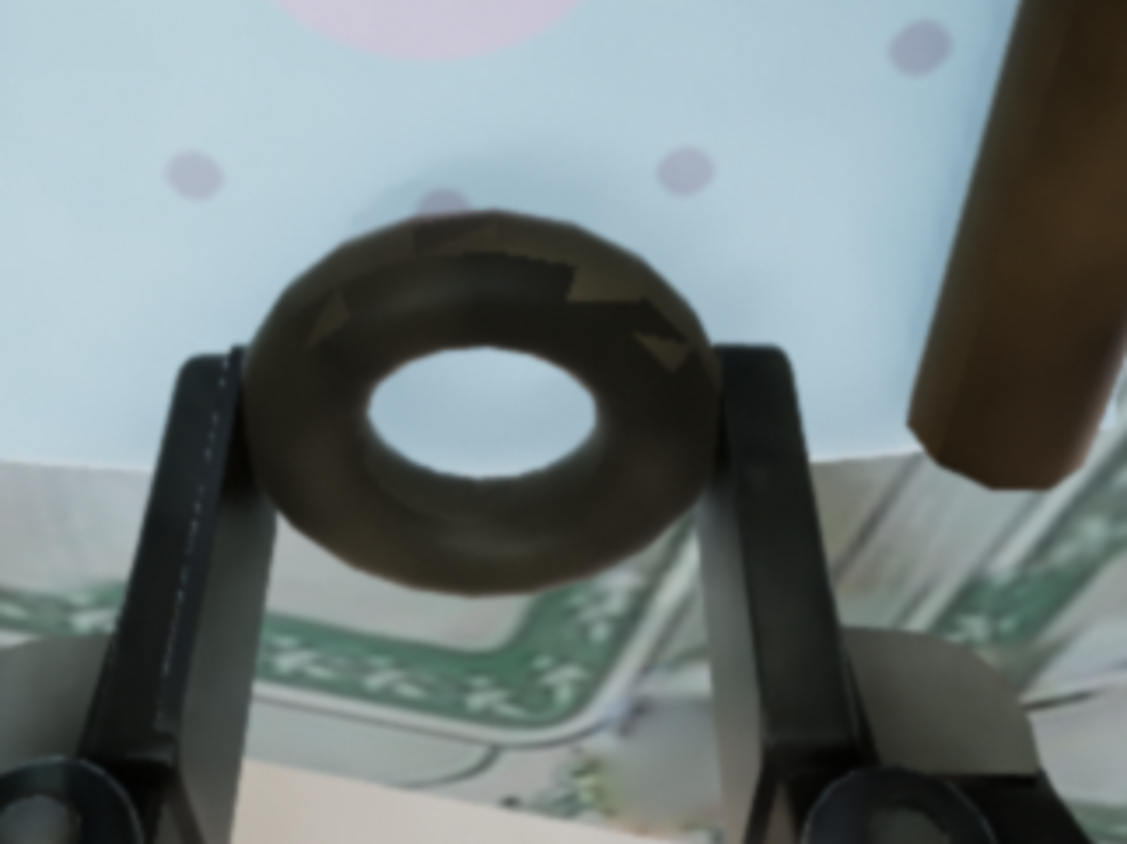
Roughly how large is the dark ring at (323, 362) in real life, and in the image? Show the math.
Real span ≈ 3.8 cm
Opposite edges: (245, 417), (720, 389)
Span in pixels = √((720 - 245)² + (417 - 389)²) = 476 px
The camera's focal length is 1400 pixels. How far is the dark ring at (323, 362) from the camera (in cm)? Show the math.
Depth = focal length · real span / span in pixels = 1400 · 3.8 / 476 = 11.2 cm
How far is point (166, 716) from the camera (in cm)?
9.1
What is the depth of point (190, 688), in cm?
9.4
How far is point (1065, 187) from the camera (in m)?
0.11
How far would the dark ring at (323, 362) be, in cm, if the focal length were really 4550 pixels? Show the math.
Depth = focal length · real span / span in pixels = 4550 · 3.8 / 476 = 36.3 cm
